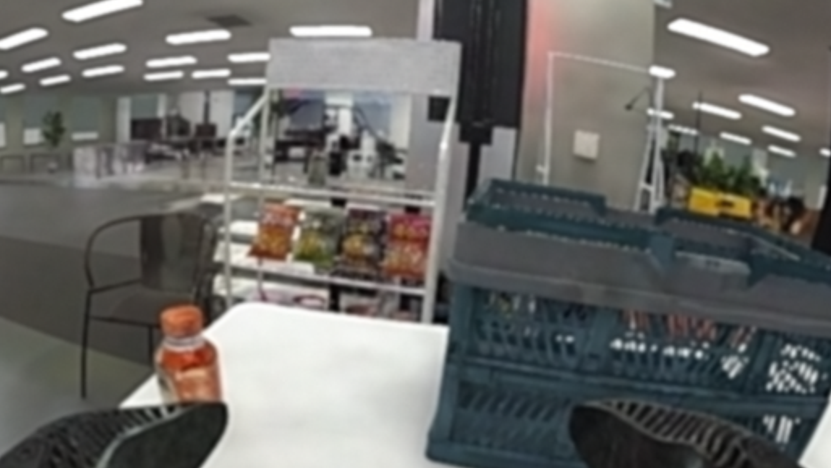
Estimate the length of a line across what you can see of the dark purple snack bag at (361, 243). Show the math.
Actual size ~ 22.2 cm
Edges: (357, 270), (367, 209)
Apparent size = sqrt((367 - 357)**2 + (270 - 209)**2) = 62 px
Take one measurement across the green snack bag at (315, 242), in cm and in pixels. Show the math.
Actual size ~ 21.7 cm
Edges: (311, 263), (325, 206)
Apparent size = sqrt((325 - 311)**2 + (263 - 206)**2) = 59 px
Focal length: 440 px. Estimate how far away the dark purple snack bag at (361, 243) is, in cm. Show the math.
Distance from the camera = focal length * actual size / apparent size = 440 * 22.2 / 62 = 157.5 cm
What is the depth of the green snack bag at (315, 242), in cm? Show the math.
Distance from the camera = focal length * actual size / apparent size = 440 * 21.7 / 59 = 161.8 cm
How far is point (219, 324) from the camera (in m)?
0.630
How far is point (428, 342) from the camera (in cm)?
65.1
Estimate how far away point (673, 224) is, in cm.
54.7
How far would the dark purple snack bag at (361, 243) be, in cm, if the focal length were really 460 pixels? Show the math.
Distance from the camera = focal length * actual size / apparent size = 460 * 22.2 / 62 = 164.7 cm
